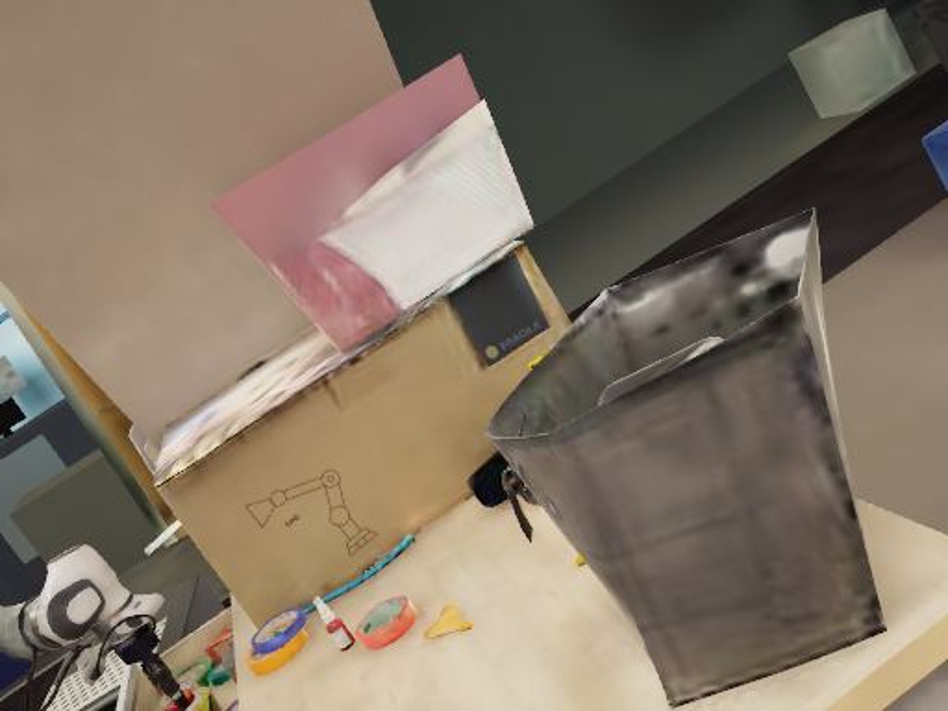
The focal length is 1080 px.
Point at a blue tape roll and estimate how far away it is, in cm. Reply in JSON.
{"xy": [267, 632], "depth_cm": 179.2}
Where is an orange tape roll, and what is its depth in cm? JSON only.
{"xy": [269, 661], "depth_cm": 171.0}
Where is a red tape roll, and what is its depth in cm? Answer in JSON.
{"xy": [391, 610], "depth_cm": 164.4}
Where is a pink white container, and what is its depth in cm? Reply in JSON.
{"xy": [354, 200], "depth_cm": 186.5}
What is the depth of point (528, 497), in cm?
117.0
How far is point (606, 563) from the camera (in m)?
1.057
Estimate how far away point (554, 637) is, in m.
1.325
